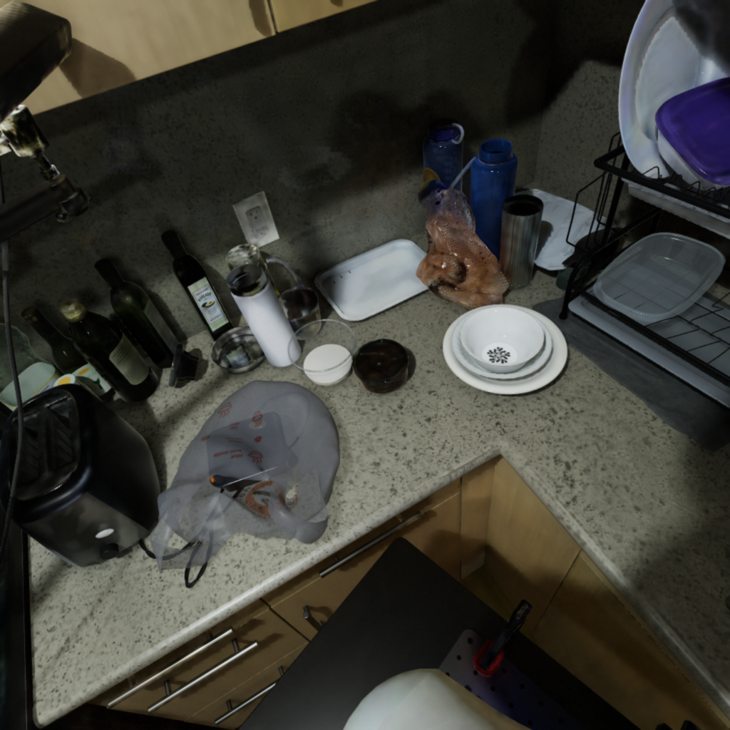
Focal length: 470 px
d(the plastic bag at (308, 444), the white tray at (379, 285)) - 48.2 cm
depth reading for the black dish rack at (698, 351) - 82.4 cm
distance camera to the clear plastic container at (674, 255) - 93.3 cm
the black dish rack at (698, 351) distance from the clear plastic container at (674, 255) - 22.3 cm
